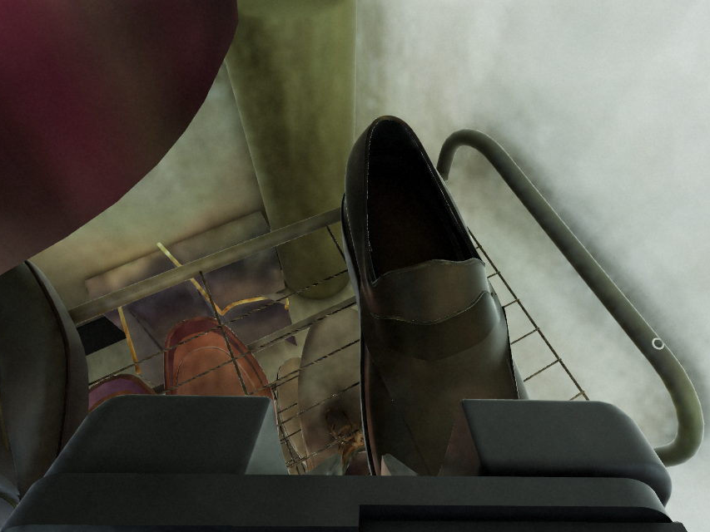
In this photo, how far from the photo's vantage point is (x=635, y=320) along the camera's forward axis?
0.918 feet

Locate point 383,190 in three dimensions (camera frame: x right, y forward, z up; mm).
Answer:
(23, 383, 61)

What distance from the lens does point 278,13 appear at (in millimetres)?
408

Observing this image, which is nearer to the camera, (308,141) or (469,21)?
(469,21)

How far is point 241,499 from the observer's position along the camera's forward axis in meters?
0.042

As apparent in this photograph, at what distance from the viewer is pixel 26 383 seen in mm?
289

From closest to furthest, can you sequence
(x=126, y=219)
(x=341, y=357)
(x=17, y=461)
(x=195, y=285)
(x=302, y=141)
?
(x=17, y=461) < (x=341, y=357) < (x=302, y=141) < (x=126, y=219) < (x=195, y=285)

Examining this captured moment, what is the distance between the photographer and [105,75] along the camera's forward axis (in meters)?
0.039

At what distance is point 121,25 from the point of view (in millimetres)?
38

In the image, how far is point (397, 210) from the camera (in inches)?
14.75

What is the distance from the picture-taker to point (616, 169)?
27.5 centimetres

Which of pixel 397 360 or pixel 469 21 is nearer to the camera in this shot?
pixel 397 360

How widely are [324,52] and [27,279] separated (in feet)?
1.008

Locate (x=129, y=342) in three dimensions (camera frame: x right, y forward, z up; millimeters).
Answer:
(-311, 671, -105)

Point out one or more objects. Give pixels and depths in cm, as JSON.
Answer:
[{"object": "shoe rack", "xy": [663, 357], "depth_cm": 26.9}]

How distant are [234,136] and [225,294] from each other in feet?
1.068

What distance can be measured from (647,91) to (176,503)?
28.0 centimetres

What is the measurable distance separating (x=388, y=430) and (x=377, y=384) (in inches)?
1.09
